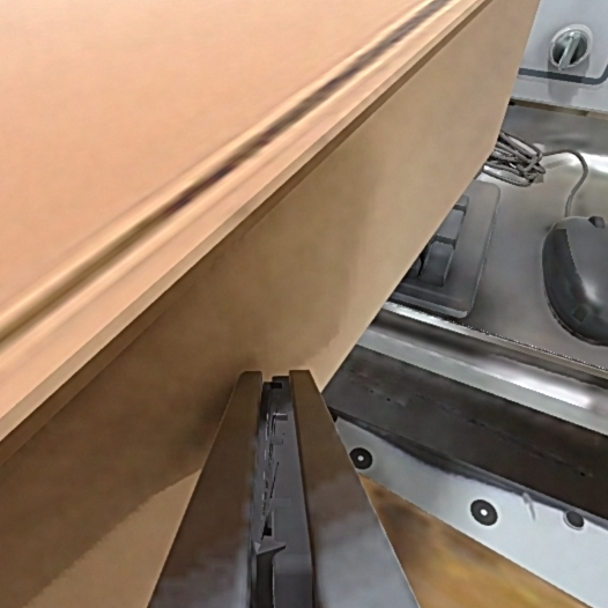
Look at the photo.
Of the two, the spot at pixel (309,377) and the dark grey computer mouse located at (585,297), which one is farther back?
The dark grey computer mouse located at (585,297)

Work out how far the spot at pixel (467,325) is from the camera's viewpoint. Report lengths in cm.
33.0 centimetres

What's the distance from my viewpoint to the spot at pixel (509,457), in cm?
64.6 centimetres

